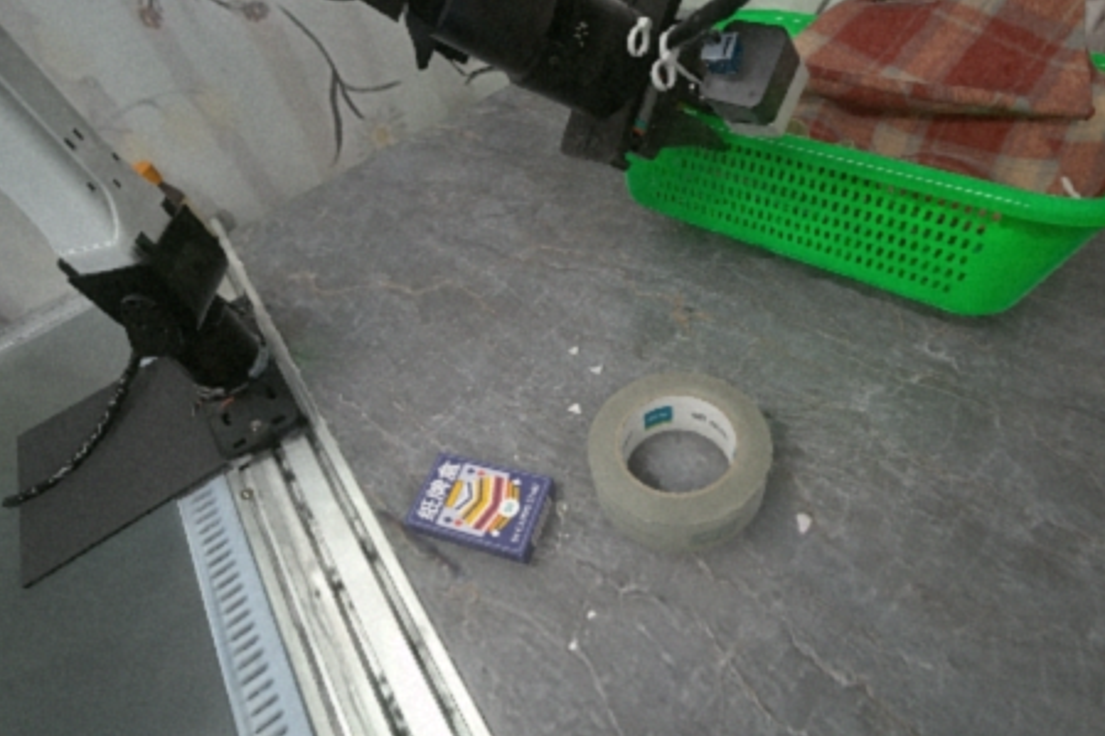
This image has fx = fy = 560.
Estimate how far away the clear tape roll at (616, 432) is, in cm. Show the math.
Physical size ~ 12.2 cm
Opposite edges: (680, 371), (680, 553)
Size in the image = 553 - 371 = 182 px
Distance = focal length * physical size / size in the image = 560 * 12.2 / 182 = 37.5 cm
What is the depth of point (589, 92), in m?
0.301
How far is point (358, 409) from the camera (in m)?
0.482
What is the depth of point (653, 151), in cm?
32.3
